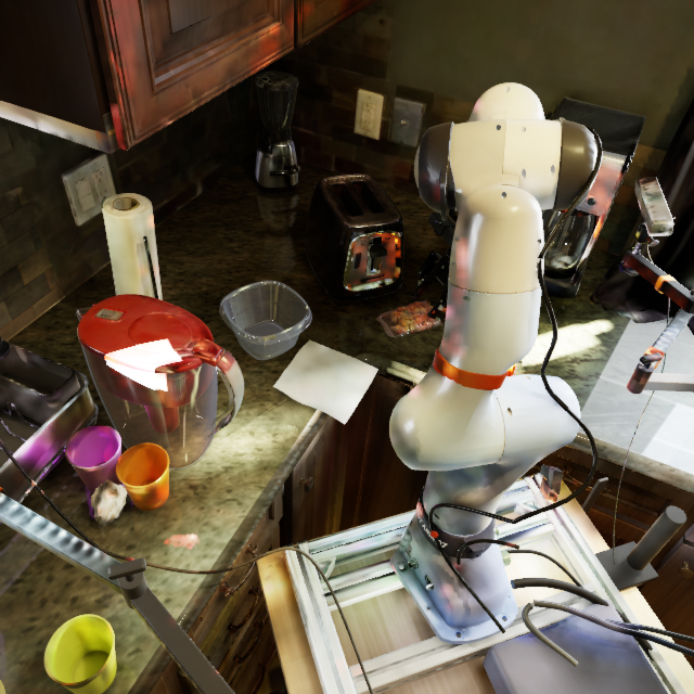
Would you say the blender at pixel 274,175 sits under 400 centimeters away from the camera? Yes or no?
Answer: yes
Find the distance between pixel 433,578 and the camera. Answer in centimeters.
Answer: 93.6 centimeters
Can you see whether pixel 398,665 or the toaster at pixel 346,262 is farther from the camera?
Answer: the toaster at pixel 346,262
Determine whether the clear plastic bowl at pixel 271,297 is located at a distance greater than 300 centimeters from the camera. Yes or no?
Answer: no
